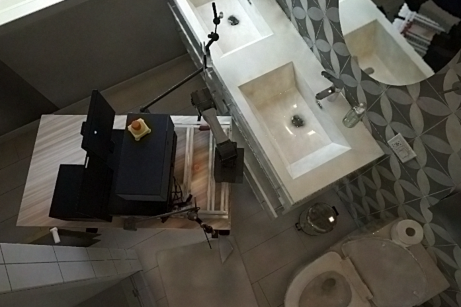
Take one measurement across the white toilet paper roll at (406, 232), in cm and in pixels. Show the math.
Physical span ≈ 14.6 cm
Opposite edges: (391, 237), (422, 228)
Span in pixels = √((422 − 391)² + (237 − 228)²) = 32 px
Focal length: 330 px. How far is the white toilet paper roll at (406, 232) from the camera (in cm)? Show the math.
Depth = focal length × physical span ÷ span in pixels = 330 × 14.6 ÷ 32 = 150.6 cm
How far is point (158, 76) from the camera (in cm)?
274.0
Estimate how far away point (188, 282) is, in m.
2.199
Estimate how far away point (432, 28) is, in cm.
99.3
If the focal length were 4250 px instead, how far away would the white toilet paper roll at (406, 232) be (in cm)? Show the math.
Depth = focal length × physical span ÷ span in pixels = 4250 × 14.6 ÷ 32 = 1939.1 cm
